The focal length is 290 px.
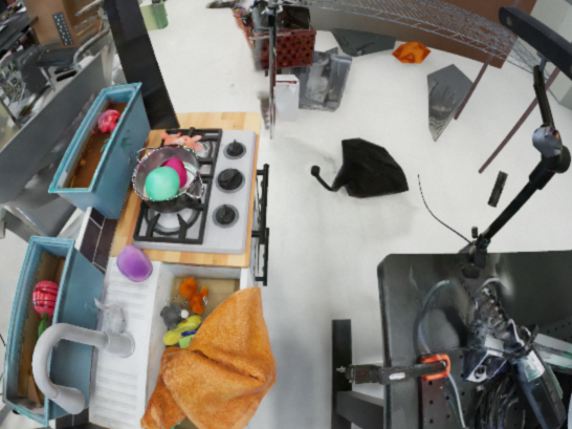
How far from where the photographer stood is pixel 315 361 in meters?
0.922

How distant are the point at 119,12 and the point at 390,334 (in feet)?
2.201

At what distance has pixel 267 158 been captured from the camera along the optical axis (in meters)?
1.340

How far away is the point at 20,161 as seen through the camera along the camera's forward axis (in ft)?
1.266

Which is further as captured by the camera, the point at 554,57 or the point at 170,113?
the point at 170,113

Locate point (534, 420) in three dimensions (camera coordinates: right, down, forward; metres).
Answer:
(0.379, 0.305, 0.233)

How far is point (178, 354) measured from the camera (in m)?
0.393

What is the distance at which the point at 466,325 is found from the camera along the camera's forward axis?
0.324m

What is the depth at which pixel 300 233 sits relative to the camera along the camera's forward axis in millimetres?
1162

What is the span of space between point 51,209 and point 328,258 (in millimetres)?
999

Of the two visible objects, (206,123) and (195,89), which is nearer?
(206,123)

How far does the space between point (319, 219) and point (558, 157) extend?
100.8 cm

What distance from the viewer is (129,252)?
433 millimetres

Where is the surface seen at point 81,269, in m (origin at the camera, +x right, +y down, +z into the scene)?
(-0.300, 0.078, 0.341)

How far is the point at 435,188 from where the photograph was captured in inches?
51.68

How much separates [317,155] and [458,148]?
886 mm

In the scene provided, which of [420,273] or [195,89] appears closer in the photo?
[420,273]
